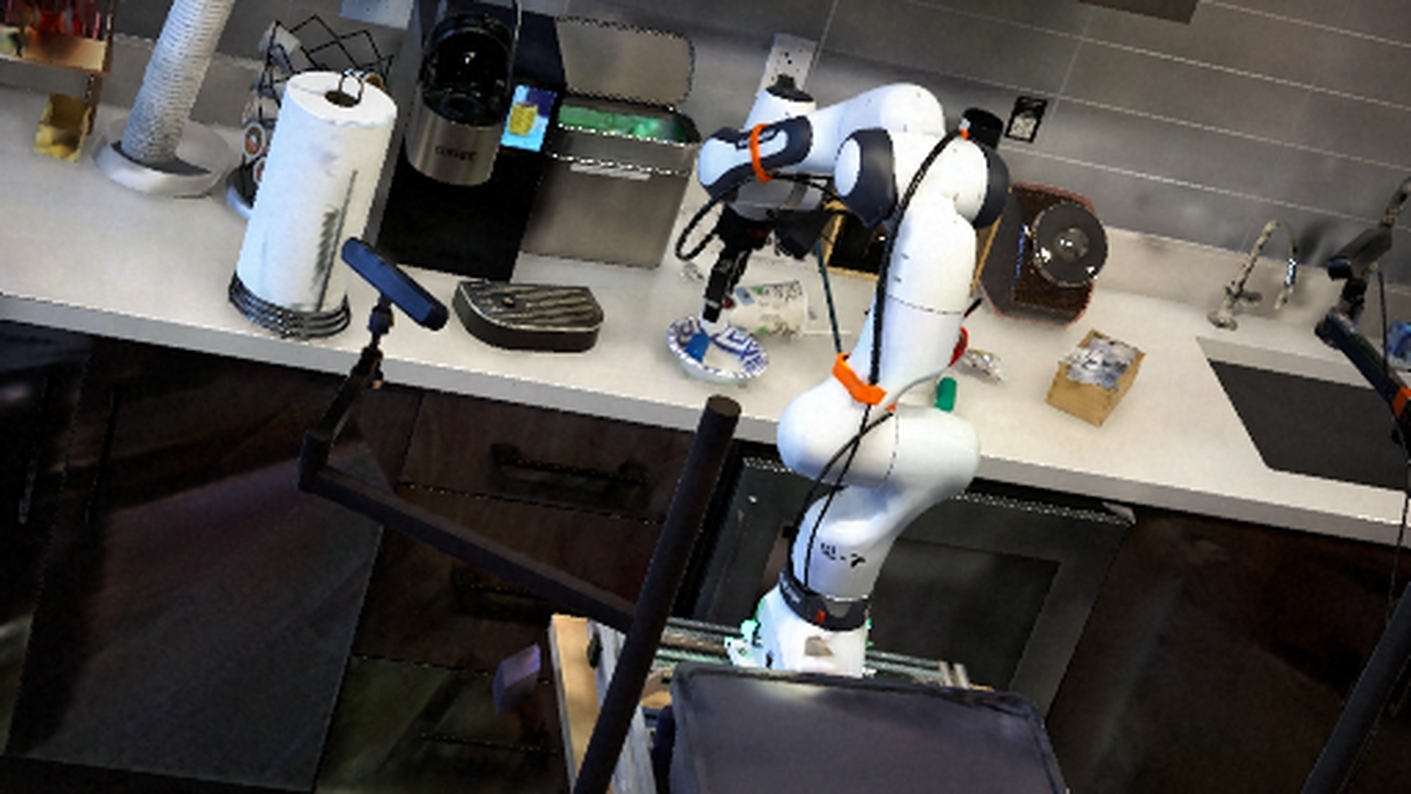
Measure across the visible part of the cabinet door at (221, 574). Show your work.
Physical size ~ 44.8 cm
Edges: (50, 538), (363, 604)
Apparent size = sqrt((363 - 50)**2 + (604 - 538)**2) = 320 px
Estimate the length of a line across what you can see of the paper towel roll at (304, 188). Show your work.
Physical size ~ 14.4 cm
Edges: (262, 177), (369, 206)
Apparent size = sqrt((369 - 262)**2 + (206 - 177)**2) = 111 px
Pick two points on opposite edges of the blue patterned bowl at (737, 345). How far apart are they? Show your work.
Physical size ~ 14.7 cm
Edges: (667, 337), (765, 370)
Apparent size = sqrt((765 - 667)**2 + (370 - 337)**2) = 103 px
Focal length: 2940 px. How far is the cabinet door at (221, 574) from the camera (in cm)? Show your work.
Distance from the camera = focal length * physical size / apparent size = 2940 * 44.8 / 320 = 411.6 cm
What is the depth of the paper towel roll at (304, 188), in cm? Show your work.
Distance from the camera = focal length * physical size / apparent size = 2940 * 14.4 / 111 = 381.4 cm
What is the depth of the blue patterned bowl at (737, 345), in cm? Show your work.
Distance from the camera = focal length * physical size / apparent size = 2940 * 14.7 / 103 = 419.6 cm
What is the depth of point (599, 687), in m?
3.65
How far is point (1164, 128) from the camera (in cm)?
466.9
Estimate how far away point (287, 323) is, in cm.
391.3
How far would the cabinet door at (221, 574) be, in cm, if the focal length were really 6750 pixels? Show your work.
Distance from the camera = focal length * physical size / apparent size = 6750 * 44.8 / 320 = 945.0 cm
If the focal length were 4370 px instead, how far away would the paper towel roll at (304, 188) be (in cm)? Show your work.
Distance from the camera = focal length * physical size / apparent size = 4370 * 14.4 / 111 = 566.9 cm
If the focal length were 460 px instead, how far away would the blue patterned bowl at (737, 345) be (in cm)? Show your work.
Distance from the camera = focal length * physical size / apparent size = 460 * 14.7 / 103 = 65.7 cm
